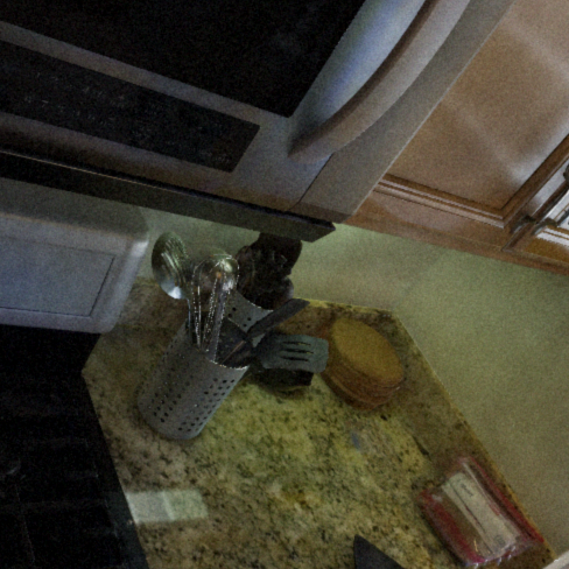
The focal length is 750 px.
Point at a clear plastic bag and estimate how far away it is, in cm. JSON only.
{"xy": [483, 532], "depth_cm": 133.6}
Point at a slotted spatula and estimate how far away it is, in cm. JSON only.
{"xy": [274, 358], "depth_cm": 111.2}
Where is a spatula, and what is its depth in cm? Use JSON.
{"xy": [372, 566], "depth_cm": 119.1}
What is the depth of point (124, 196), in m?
0.633
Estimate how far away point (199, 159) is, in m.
0.604
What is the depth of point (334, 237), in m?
1.404
